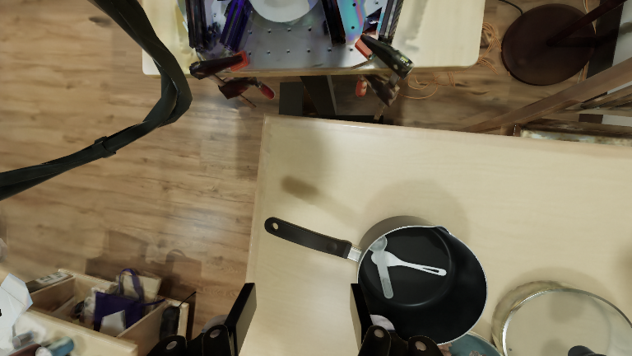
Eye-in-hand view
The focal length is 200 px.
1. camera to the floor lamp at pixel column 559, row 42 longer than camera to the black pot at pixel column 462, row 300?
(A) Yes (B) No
A
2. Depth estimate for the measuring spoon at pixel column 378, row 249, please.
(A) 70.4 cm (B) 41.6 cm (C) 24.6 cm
B
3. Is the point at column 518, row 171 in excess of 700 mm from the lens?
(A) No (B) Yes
A
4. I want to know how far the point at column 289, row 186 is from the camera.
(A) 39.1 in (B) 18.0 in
B
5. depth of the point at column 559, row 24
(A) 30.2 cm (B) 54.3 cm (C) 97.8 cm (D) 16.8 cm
C
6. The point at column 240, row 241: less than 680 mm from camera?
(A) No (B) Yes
A
